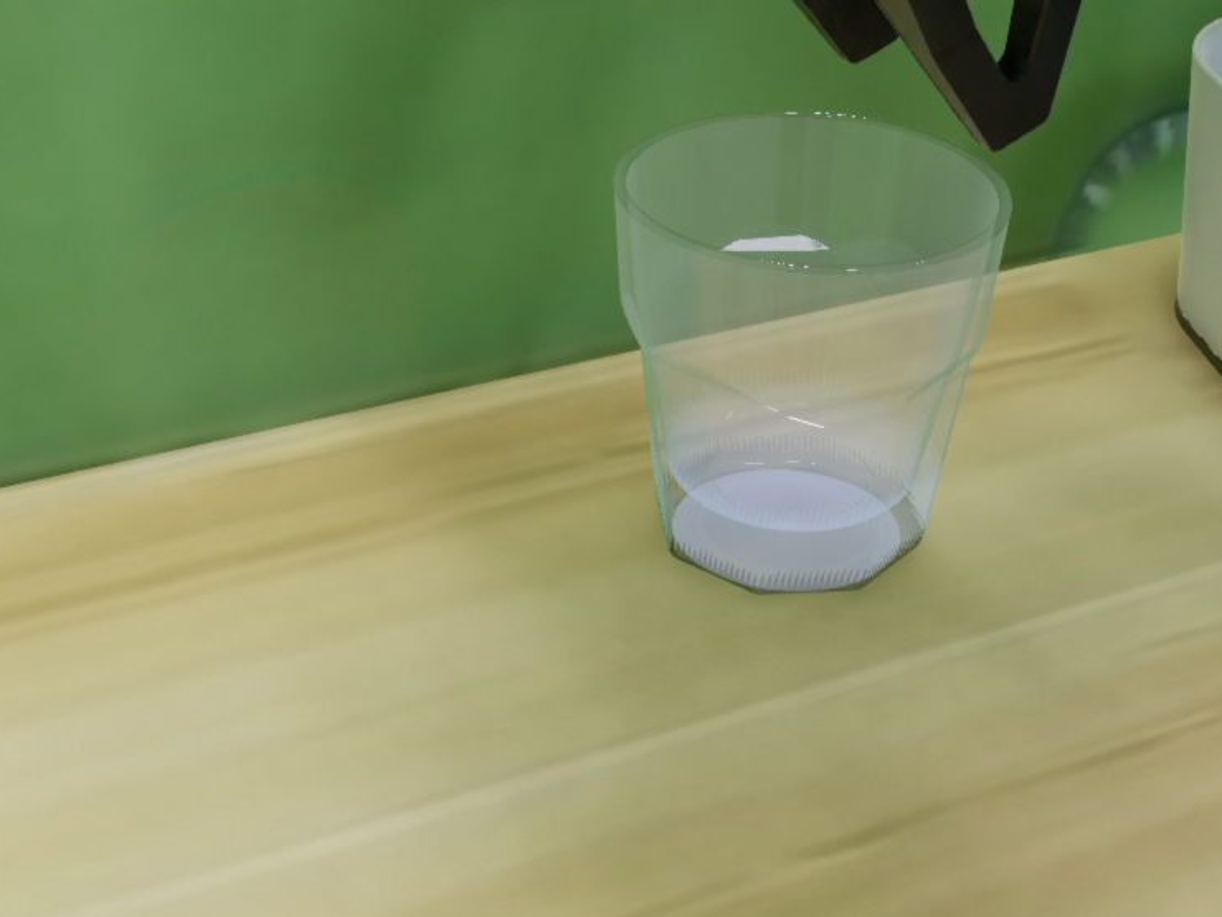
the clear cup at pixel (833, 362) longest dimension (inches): 4.4
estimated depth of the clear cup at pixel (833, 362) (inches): 18.0
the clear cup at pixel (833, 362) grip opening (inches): 2.9
